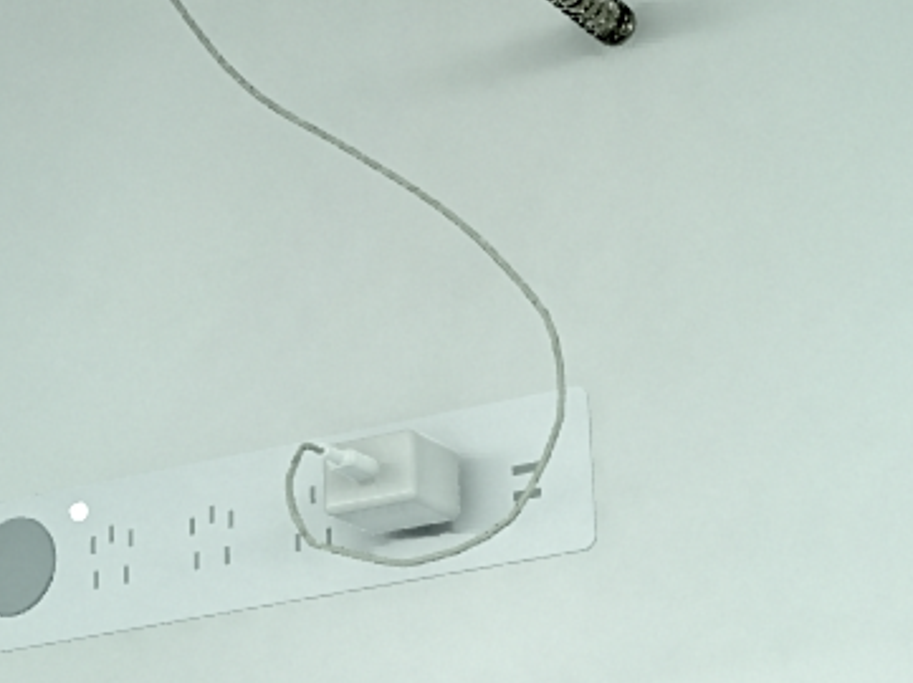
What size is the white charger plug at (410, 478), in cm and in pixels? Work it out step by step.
Physical size: about 4.6 cm
Endpoints: (324, 493), (457, 470)
Apparent size = sqrt((457 - 324)^2 + (493 - 470)^2) = 135 px
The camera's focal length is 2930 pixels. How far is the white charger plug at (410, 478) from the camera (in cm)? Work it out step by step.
Distance from the camera = focal length * physical size / apparent size = 2930 * 4.6 / 135 = 99.8 cm
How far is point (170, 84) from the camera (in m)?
1.112
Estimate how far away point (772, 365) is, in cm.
95.4
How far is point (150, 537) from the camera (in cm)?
104.9
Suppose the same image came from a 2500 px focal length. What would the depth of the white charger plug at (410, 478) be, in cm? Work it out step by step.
Distance from the camera = focal length * physical size / apparent size = 2500 * 4.6 / 135 = 85.2 cm
